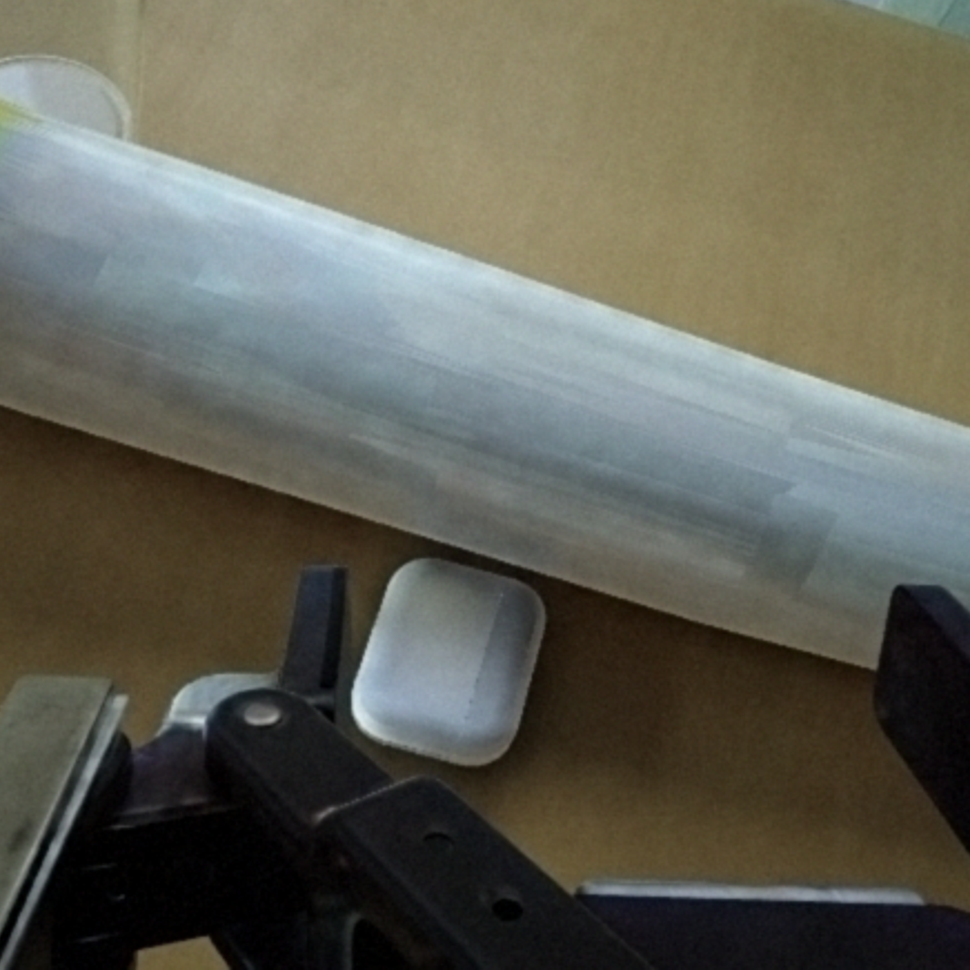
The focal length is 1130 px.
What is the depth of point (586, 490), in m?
0.276
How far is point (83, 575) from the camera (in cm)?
31.0
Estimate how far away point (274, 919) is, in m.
0.117
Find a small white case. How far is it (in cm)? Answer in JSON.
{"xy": [421, 686], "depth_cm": 28.7}
